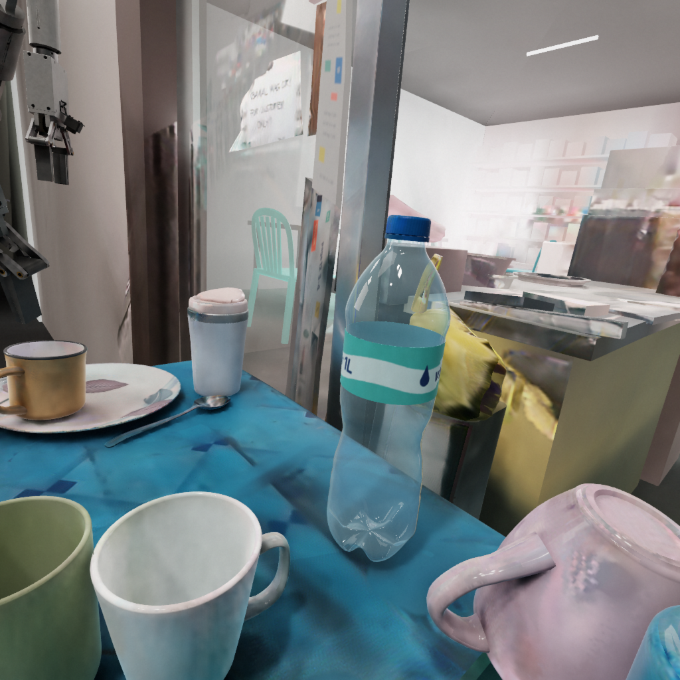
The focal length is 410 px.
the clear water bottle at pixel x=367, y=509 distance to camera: 315 mm
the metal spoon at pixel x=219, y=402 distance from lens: 605 mm
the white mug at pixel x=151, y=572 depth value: 262 mm
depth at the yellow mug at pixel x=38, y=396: 484 mm
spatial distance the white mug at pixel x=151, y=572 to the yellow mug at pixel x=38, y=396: 333 mm
